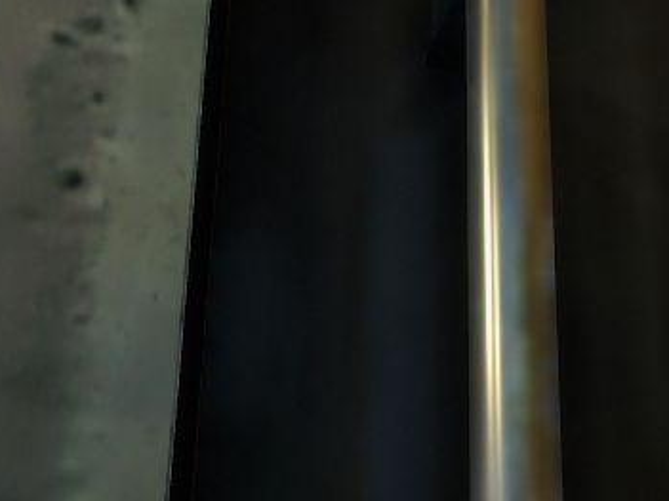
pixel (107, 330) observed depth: 107 millimetres.
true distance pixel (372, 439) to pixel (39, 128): 64 millimetres.
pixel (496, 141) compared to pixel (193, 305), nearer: Pixel (496, 141).
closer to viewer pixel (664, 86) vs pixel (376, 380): Pixel (376, 380).
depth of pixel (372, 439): 128 millimetres.
